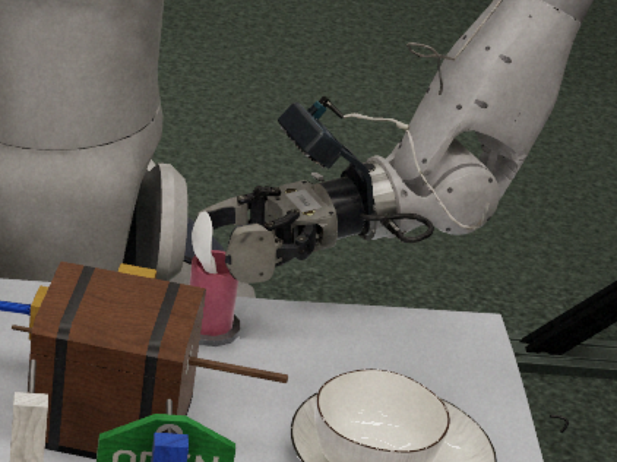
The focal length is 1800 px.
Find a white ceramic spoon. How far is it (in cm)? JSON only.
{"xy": [209, 266], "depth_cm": 171.0}
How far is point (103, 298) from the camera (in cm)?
157.1
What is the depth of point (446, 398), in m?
1.700
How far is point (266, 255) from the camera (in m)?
1.685
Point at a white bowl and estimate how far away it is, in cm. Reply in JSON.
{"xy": [361, 418], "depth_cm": 161.4}
